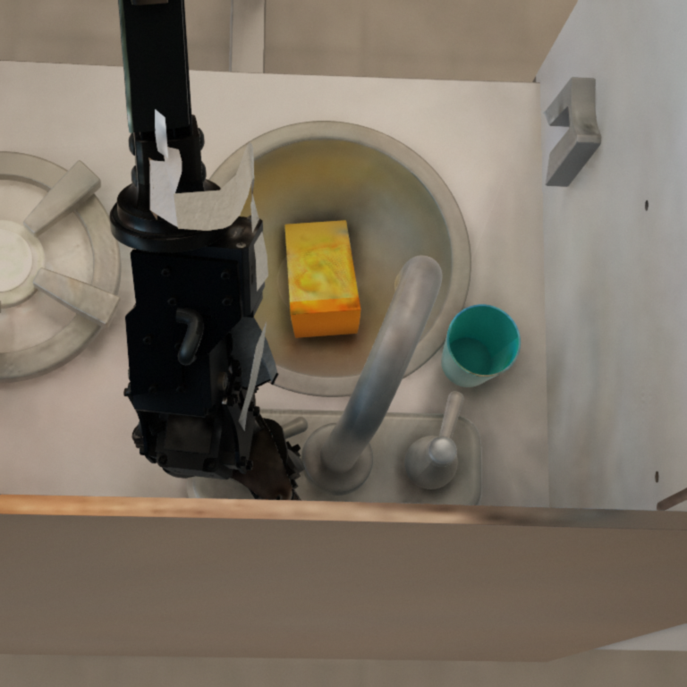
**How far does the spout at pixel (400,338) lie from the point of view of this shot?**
812 mm

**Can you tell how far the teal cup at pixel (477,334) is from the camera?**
979 mm

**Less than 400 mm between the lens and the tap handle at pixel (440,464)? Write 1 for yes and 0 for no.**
0

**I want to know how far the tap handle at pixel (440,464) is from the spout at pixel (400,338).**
120 mm

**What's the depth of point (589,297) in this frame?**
895 mm

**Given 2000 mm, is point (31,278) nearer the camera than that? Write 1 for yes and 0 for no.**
1

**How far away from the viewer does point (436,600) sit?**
952 mm

